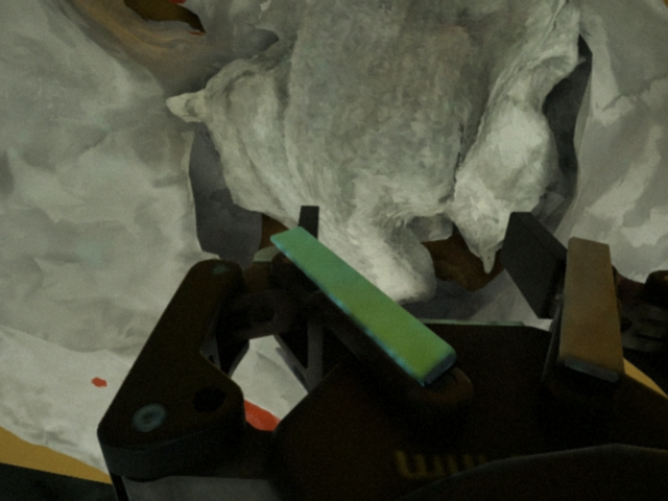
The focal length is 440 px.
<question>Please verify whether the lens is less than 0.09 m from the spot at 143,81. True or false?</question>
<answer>False.</answer>
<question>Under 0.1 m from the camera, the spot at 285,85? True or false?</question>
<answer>False.</answer>
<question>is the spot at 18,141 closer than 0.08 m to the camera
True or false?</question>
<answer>False.</answer>
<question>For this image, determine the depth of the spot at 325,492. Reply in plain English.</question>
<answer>The depth at the spot at 325,492 is 0.066 m.</answer>
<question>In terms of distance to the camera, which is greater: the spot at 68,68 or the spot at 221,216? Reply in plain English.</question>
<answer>Measured from the camera, the farther of the spot at 68,68 and the spot at 221,216 is the spot at 221,216.</answer>
